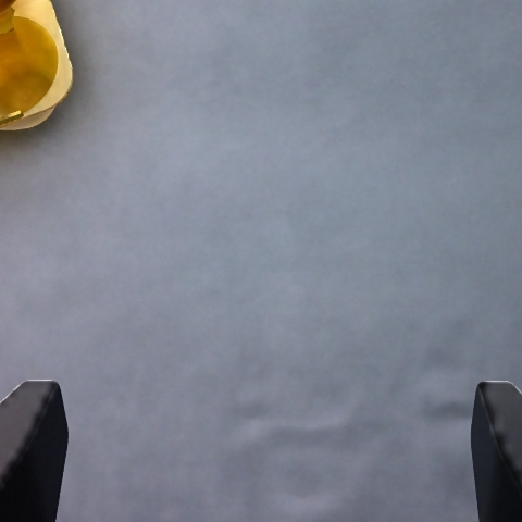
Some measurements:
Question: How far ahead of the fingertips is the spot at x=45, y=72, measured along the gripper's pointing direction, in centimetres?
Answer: About 27.0 centimetres

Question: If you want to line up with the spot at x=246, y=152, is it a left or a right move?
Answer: Left

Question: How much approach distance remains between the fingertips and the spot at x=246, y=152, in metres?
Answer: About 0.236 metres

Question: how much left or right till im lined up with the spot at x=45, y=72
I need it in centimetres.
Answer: Left 10.0 centimetres

